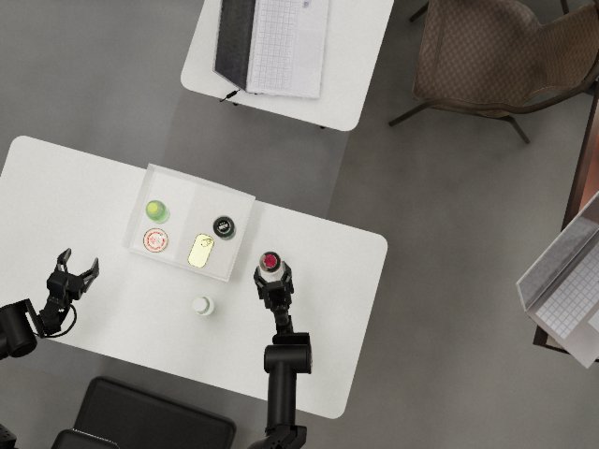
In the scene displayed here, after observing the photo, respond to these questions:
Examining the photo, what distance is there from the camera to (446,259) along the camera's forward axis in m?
3.418

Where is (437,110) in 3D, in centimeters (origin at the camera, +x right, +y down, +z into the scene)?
(55.9, -46.1, 348.2)

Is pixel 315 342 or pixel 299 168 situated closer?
pixel 315 342

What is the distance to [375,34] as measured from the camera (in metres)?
2.812

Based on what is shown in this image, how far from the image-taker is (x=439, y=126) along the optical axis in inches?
136.80

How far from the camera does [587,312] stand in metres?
2.461

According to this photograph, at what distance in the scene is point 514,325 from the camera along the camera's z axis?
3.394 metres

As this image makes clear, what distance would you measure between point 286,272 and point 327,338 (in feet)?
0.895

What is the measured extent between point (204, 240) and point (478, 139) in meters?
1.407

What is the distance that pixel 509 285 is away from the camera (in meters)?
3.410

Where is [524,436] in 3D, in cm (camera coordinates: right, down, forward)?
(87.7, 82.6, 334.9)

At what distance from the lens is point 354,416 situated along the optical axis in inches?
131.75

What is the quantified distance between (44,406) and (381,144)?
1.678m

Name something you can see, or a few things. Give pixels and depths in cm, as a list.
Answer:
- round can (158, 244): 258.6 cm
- rectangular can (198, 249): 256.8 cm
- chair (467, 65): 309.2 cm
- black-capped bottle (226, 236): 252.8 cm
- red-capped bottle (279, 263): 252.6 cm
- green bottle (160, 218): 252.3 cm

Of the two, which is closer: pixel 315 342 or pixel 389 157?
pixel 315 342

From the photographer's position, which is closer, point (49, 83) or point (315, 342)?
point (315, 342)

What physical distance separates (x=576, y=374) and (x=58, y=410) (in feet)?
6.648

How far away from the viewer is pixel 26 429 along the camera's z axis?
3321 mm
